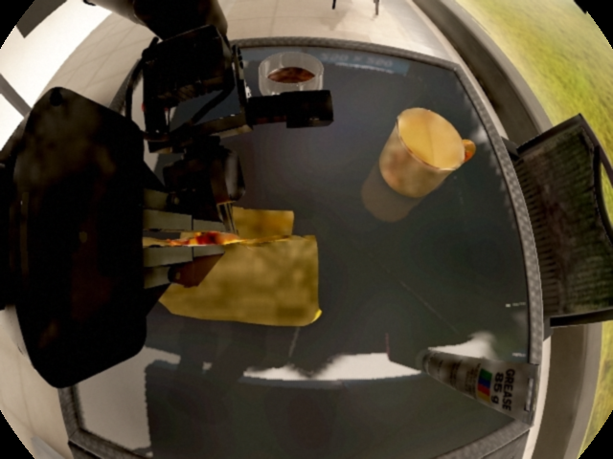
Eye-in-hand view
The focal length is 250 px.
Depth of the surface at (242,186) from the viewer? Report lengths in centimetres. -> Roughly 24.8 centimeters
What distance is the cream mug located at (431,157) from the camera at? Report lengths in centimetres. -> Roughly 31.5 centimeters
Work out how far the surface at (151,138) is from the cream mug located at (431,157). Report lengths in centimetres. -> Roughly 34.7 centimeters
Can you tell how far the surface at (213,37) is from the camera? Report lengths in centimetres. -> Roughly 17.0 centimeters
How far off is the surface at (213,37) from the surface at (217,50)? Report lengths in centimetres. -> Roughly 2.4 centimeters
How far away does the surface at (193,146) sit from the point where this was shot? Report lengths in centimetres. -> Roughly 19.3 centimeters
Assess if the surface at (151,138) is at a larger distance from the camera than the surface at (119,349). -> Yep
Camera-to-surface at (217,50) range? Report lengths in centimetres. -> Roughly 16.7 centimeters
